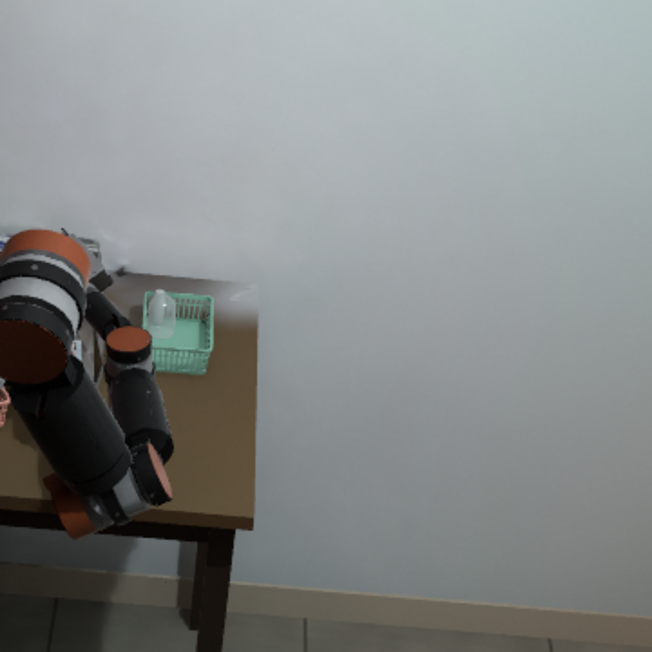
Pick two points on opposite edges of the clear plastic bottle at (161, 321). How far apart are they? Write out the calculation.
Actual size ≈ 8.0 cm
Edge pixels: (161, 293), (161, 338)
Size in the image = 338 - 293 = 45 px
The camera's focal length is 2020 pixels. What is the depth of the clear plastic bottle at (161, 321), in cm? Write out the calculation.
Depth = focal length × actual size / size in the image = 2020 × 8.0 / 45 = 359.1 cm
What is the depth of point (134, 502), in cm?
276.4
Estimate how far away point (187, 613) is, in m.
4.052
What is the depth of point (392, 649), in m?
4.026
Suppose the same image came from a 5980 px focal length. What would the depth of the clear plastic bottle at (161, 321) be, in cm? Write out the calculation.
Depth = focal length × actual size / size in the image = 5980 × 8.0 / 45 = 1063.1 cm
